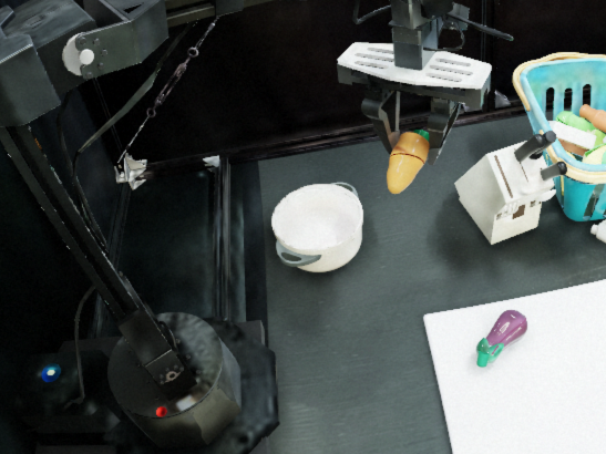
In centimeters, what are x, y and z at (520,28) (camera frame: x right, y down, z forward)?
(33.2, -29.7, 82.1)

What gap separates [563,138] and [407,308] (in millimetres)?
339

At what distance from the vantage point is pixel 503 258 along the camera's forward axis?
0.731m

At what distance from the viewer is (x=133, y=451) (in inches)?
23.12

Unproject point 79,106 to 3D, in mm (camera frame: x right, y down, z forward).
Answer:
(-326, -170, 802)

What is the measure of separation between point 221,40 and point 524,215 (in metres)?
0.479

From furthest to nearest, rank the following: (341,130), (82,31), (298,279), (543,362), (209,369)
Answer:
(341,130) → (298,279) → (543,362) → (209,369) → (82,31)

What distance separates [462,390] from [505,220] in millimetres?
227

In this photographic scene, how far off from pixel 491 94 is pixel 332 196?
316 millimetres

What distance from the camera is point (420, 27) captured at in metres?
0.505

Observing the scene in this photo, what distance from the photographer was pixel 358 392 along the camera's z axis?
2.102 feet

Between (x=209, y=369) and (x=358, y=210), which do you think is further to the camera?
(x=358, y=210)

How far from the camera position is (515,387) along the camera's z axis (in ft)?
1.981

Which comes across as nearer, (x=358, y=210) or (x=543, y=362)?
(x=543, y=362)

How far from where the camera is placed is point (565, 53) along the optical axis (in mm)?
805

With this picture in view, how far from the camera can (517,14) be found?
2.636ft

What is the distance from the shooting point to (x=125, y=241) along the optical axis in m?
0.858
